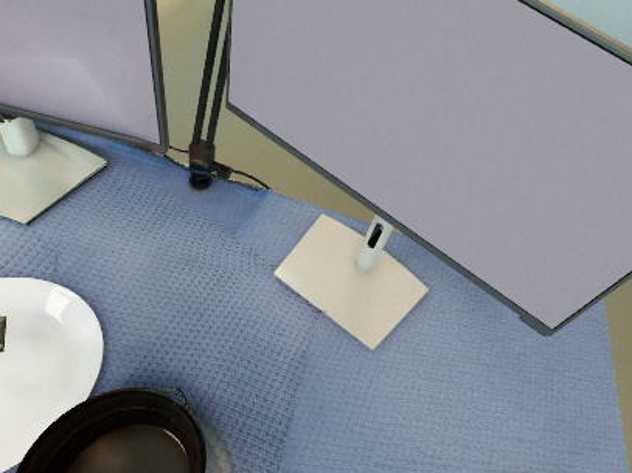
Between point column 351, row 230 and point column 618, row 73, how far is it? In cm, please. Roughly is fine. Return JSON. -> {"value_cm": 55}
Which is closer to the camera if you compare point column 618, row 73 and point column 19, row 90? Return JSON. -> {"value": "point column 618, row 73"}
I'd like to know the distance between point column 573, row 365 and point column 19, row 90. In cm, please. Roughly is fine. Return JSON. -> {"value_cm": 92}
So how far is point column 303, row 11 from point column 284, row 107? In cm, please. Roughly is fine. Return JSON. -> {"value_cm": 13}
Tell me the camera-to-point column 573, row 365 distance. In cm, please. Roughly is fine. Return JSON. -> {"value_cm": 74}
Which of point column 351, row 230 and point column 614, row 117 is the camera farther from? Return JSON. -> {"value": "point column 351, row 230"}
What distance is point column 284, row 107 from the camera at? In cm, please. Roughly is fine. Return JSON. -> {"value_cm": 57}
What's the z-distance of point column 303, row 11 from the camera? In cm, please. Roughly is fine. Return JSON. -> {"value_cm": 46}
